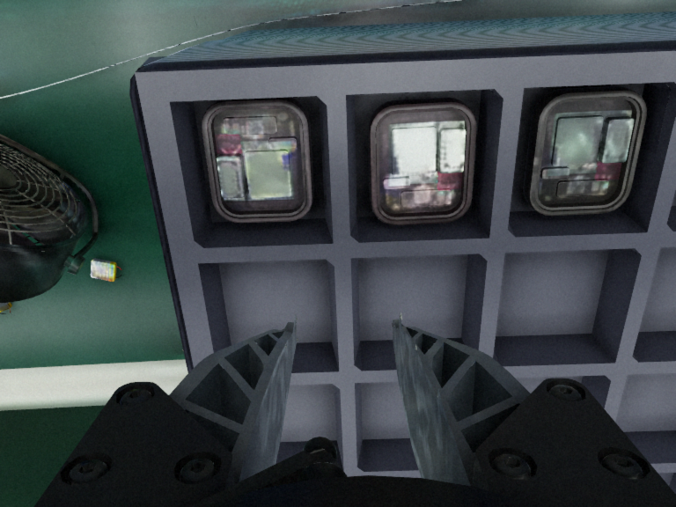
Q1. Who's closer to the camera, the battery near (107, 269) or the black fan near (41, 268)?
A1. The black fan

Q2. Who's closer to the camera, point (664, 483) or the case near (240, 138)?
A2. Point (664, 483)

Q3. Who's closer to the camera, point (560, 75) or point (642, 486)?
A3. Point (642, 486)

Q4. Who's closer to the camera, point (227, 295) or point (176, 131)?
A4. Point (176, 131)

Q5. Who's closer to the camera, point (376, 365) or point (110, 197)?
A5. Point (376, 365)

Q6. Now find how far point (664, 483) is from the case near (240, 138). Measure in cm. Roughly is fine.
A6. About 15 cm

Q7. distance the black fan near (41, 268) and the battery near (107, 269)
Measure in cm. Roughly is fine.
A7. About 10 cm

